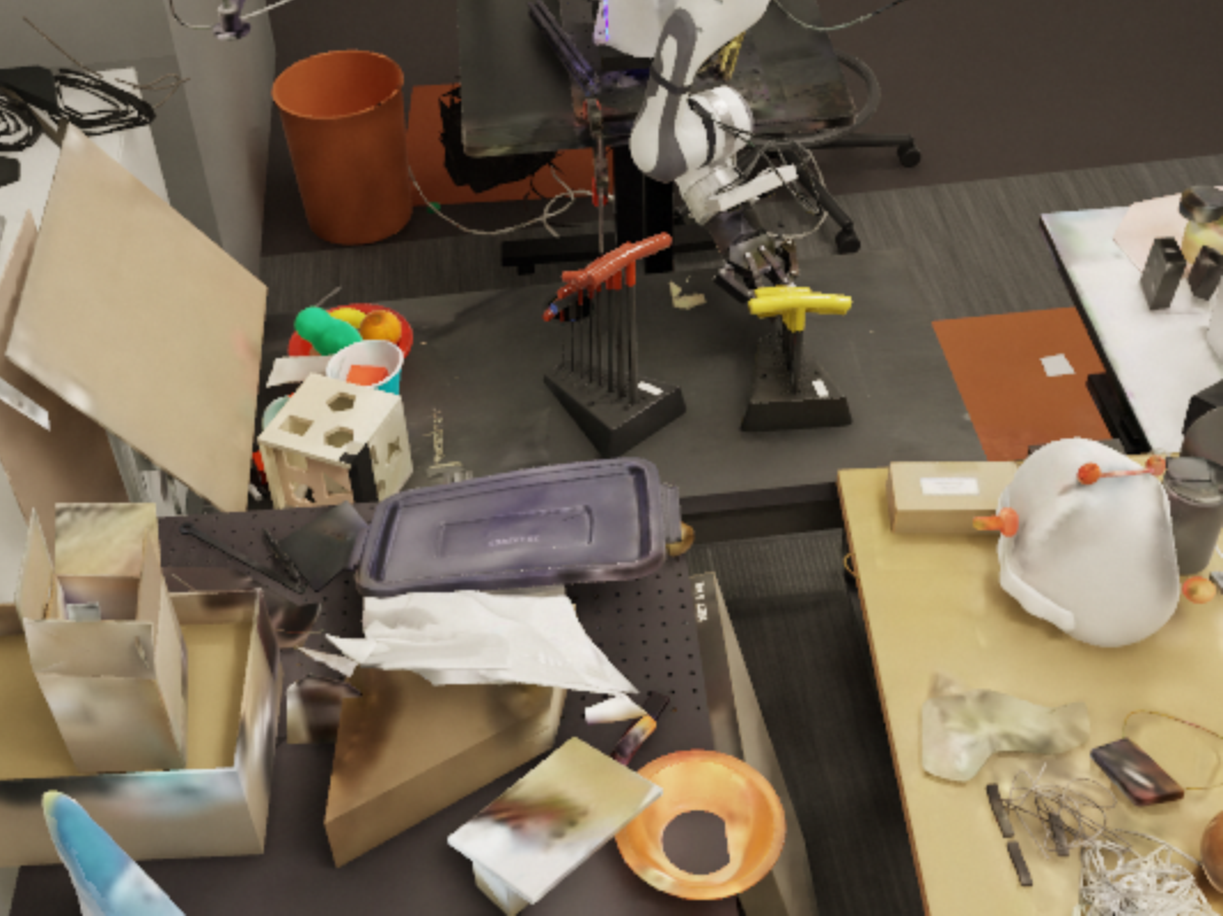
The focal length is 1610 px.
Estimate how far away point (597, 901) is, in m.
1.64
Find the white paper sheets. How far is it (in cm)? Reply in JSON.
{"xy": [551, 639], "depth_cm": 174.1}
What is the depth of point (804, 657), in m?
2.90
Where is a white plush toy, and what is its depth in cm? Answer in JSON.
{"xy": [1104, 552], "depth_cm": 181.4}
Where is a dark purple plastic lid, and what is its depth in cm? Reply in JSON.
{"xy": [629, 526], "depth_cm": 191.8}
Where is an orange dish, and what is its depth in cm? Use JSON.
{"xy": [703, 781], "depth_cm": 171.0}
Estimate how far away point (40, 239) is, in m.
2.09
